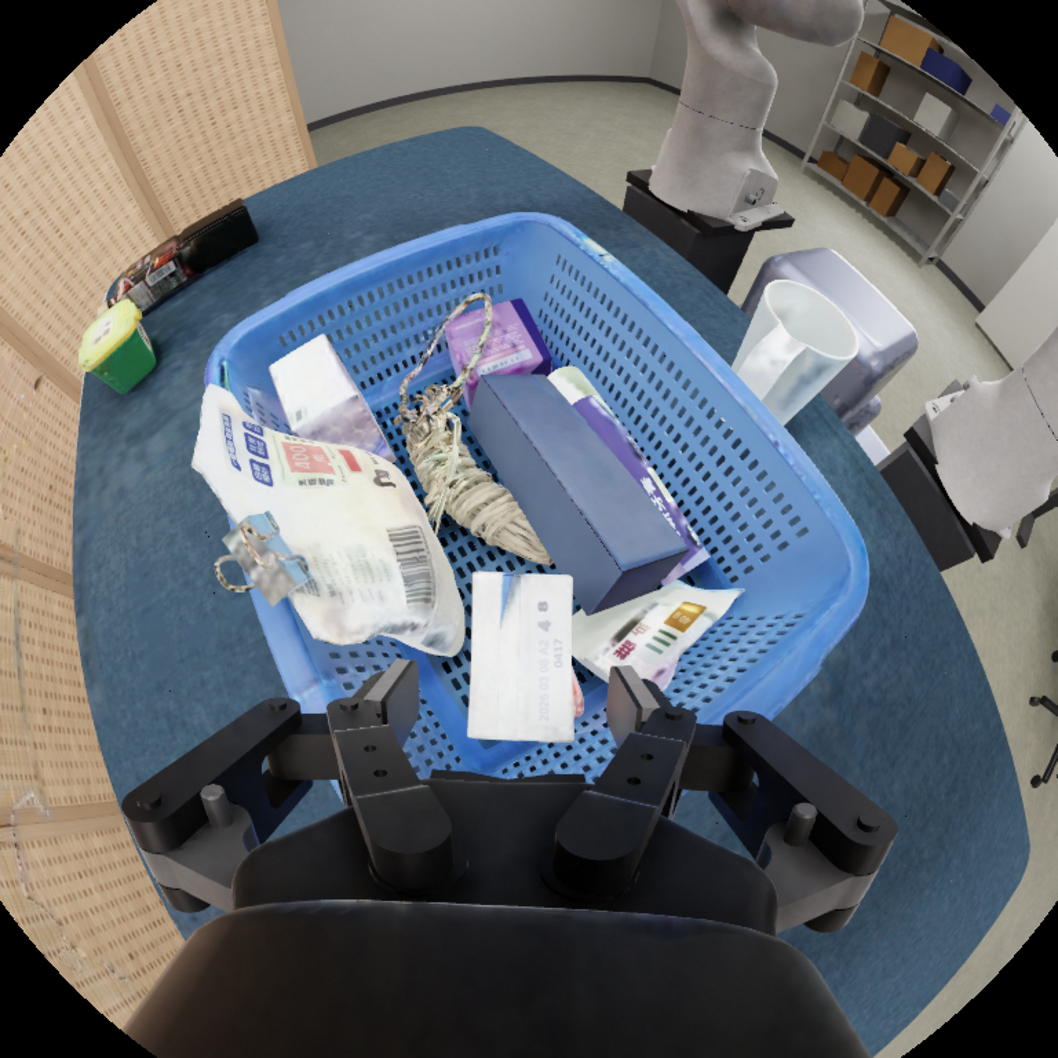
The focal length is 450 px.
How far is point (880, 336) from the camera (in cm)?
37.4
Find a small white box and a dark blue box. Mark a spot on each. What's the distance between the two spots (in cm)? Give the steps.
Small white box: at (535, 679), depth ≈ 15.7 cm
Dark blue box: at (588, 493), depth ≈ 22.2 cm
Difference in the image plane ≈ 7.8 cm
Depth difference = 22.2 − 15.7 = 6.5 cm
Total distance = √(difference in the image plane² + depth difference²) = √(7.8² + 6.5²) = 10.2 cm
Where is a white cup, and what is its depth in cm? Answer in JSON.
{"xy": [785, 321], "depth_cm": 28.7}
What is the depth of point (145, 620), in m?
0.257
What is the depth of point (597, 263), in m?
0.254
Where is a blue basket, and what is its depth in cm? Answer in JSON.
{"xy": [823, 586], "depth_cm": 19.6}
